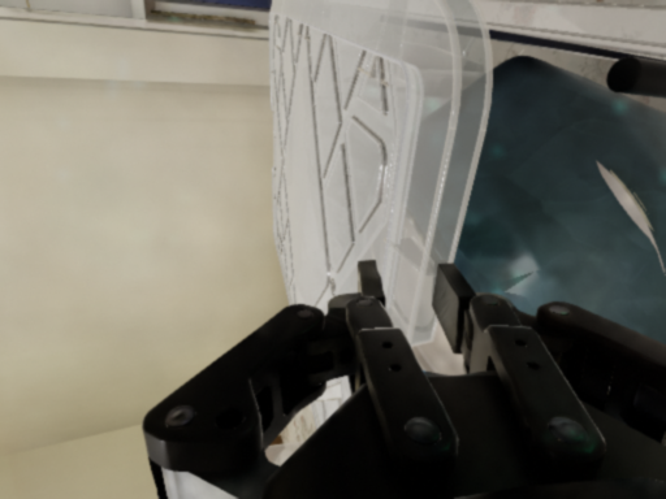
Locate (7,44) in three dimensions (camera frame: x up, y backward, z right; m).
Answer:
(0.432, -0.870, -0.687)

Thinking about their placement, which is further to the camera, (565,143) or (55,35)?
(55,35)

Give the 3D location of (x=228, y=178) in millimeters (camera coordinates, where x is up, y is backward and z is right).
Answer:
(222, -1289, -327)

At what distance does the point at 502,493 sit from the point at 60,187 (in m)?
1.342

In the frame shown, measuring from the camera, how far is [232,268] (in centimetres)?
155.6

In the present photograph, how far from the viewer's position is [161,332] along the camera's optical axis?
65.44 inches

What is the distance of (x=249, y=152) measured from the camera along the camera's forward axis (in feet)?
4.109

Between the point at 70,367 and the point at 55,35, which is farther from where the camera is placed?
the point at 70,367

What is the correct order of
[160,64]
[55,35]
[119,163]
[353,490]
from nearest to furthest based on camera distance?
[353,490], [55,35], [160,64], [119,163]

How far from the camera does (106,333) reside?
1560mm

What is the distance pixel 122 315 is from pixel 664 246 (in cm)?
163.5

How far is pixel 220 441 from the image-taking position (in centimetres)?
7.7

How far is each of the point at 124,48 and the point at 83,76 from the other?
115 millimetres

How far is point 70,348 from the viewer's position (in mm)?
1553

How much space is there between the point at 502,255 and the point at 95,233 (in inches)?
51.91

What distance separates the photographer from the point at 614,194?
9.30 inches

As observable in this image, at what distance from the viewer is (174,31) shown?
3.172 feet

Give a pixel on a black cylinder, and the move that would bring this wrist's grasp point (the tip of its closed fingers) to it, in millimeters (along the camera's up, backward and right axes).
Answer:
[628,81], offset (133, -115, 177)
